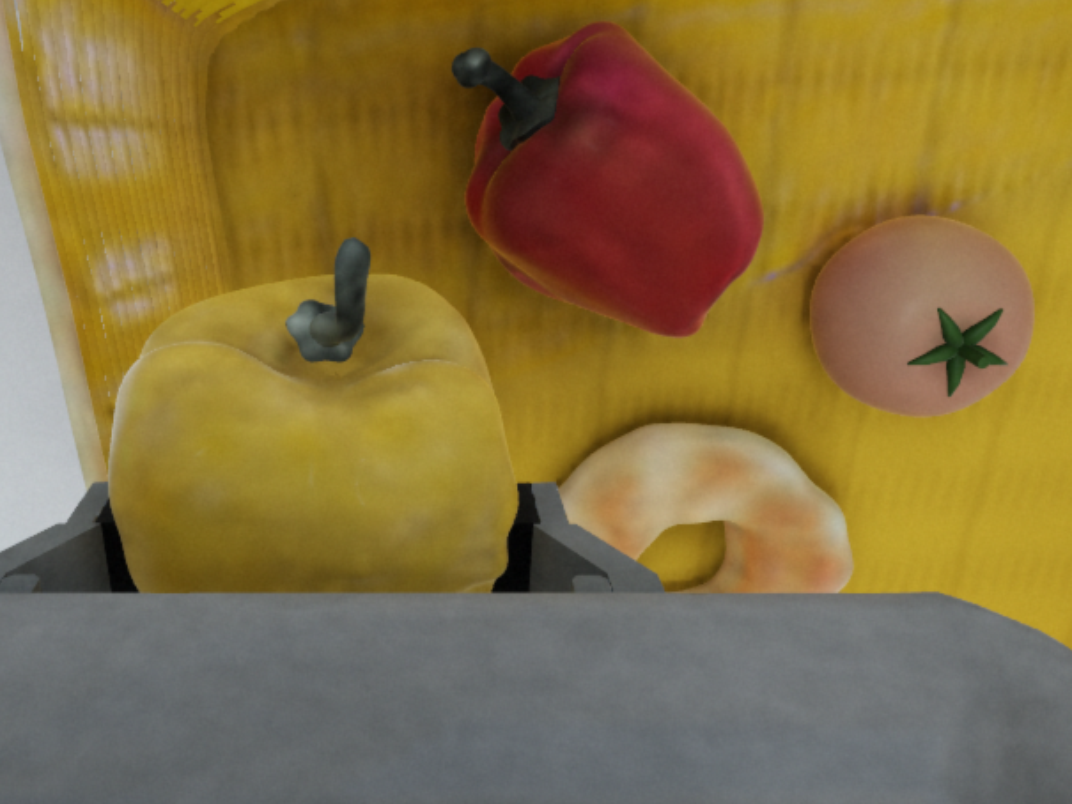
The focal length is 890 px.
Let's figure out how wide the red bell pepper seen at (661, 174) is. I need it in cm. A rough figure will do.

9 cm

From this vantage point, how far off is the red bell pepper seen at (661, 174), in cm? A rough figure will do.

21 cm

